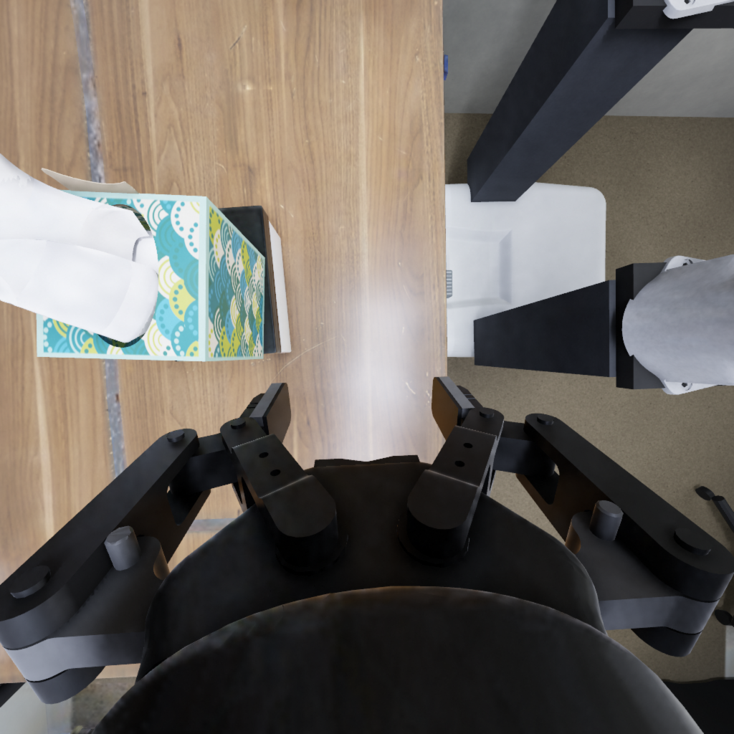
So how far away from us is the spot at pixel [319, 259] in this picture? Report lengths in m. 0.414m
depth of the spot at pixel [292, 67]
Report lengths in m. 0.402m
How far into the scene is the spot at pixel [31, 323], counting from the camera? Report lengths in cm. 40.5cm
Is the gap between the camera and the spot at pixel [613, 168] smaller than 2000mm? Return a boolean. true
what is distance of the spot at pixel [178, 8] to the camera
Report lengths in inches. 15.5in
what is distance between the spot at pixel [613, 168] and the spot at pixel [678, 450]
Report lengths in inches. 51.2in
